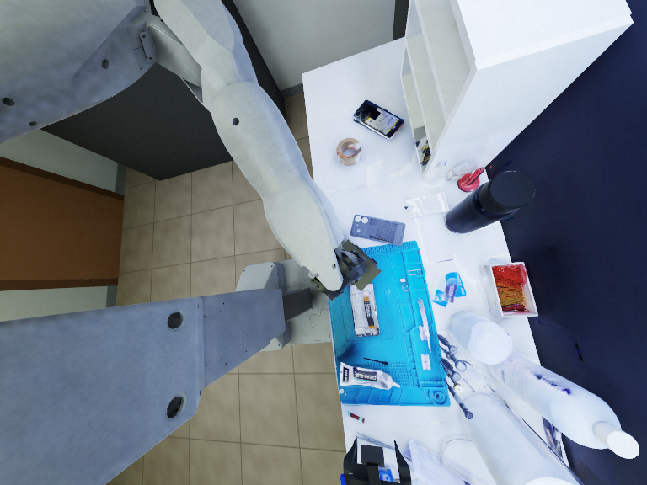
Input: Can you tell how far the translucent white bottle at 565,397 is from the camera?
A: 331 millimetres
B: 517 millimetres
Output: A
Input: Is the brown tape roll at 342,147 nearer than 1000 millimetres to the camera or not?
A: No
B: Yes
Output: B
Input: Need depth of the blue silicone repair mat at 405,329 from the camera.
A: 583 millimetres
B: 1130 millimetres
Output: A
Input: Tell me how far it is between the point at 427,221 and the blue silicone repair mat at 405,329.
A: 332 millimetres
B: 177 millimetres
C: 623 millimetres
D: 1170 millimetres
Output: A
